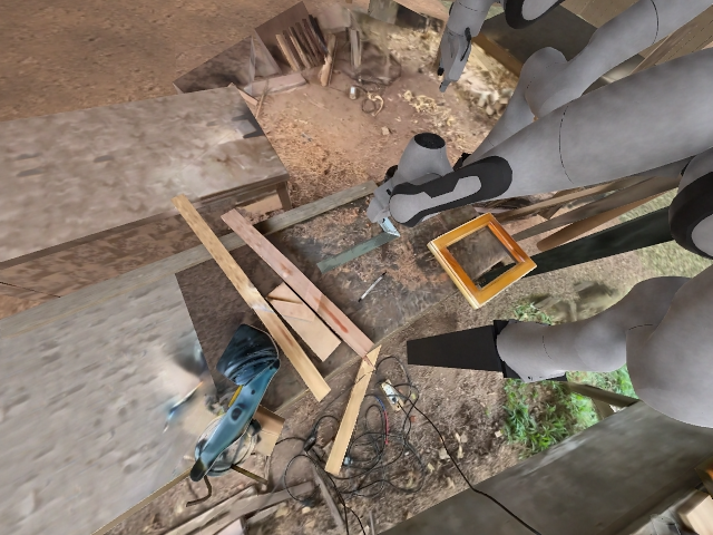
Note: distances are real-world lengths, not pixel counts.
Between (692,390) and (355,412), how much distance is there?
1.210m

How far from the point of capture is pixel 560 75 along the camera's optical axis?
60.3 cm

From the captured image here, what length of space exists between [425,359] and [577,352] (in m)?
0.729

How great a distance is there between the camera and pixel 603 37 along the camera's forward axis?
0.559 m

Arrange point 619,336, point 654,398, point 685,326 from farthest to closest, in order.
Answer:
point 619,336
point 654,398
point 685,326

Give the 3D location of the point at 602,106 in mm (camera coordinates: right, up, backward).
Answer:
(264, 173, -230)

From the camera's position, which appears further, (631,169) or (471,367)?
(471,367)

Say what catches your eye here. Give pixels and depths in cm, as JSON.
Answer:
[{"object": "blue circular saw", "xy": [221, 440], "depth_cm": 43.2}, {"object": "reddish board", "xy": [260, 241], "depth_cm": 65.0}, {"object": "light wooden batten", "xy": [263, 312], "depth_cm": 57.5}, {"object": "light wooden board", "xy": [282, 300], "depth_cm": 60.6}]

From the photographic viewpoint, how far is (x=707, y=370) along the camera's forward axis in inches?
11.60

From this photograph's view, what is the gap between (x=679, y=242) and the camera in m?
0.215

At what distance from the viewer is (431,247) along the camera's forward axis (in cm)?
76.5

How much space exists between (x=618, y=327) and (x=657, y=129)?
409 millimetres

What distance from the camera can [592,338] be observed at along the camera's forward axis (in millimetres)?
458

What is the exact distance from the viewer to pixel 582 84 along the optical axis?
1.947ft

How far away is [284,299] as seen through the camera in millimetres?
608

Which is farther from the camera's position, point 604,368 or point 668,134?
point 604,368

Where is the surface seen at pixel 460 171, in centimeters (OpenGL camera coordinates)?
(16.7, 15.5, -34.4)

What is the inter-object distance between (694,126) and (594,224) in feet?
6.322
